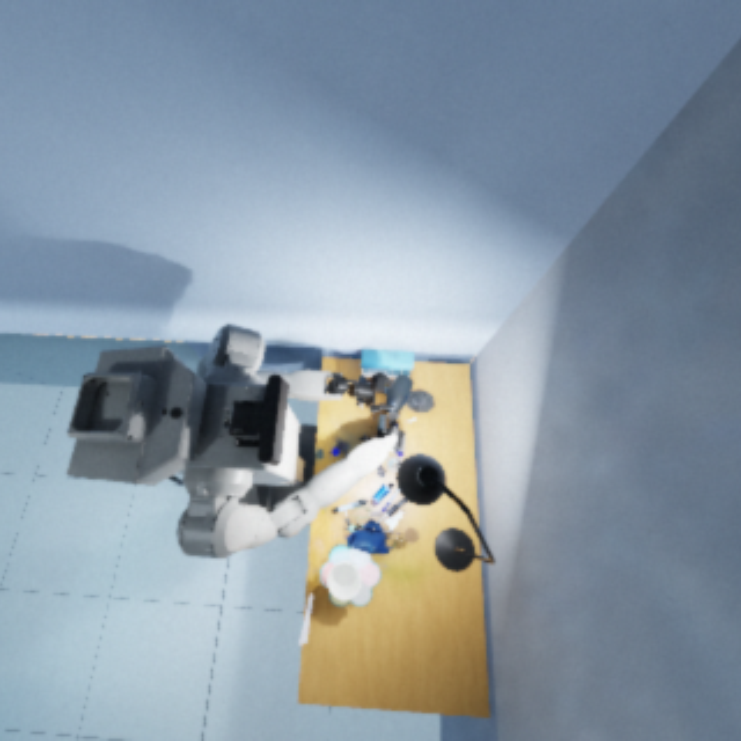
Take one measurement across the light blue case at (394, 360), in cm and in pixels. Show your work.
True size ~ 20.9 cm
Edges: (361, 360), (413, 360)
Size in pixels = 413 - 361 = 52 px
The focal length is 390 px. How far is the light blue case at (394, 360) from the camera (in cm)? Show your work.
Distance = focal length * true size / size in pixels = 390 * 20.9 / 52 = 156.7 cm
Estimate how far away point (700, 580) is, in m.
0.540
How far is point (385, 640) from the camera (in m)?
1.308
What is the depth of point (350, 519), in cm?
143.1
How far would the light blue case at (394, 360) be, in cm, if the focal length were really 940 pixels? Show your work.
Distance = focal length * true size / size in pixels = 940 * 20.9 / 52 = 377.8 cm
